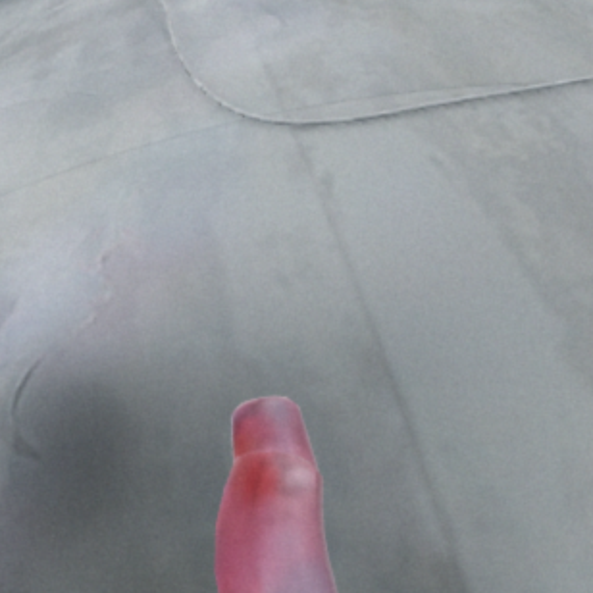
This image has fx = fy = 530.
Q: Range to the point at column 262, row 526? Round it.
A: 3 in
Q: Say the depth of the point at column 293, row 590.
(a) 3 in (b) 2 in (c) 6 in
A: (a)
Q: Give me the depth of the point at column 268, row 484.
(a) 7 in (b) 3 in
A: (b)
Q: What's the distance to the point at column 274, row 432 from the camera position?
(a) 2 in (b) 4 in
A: (b)
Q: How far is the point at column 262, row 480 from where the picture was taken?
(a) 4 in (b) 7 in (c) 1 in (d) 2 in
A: (a)
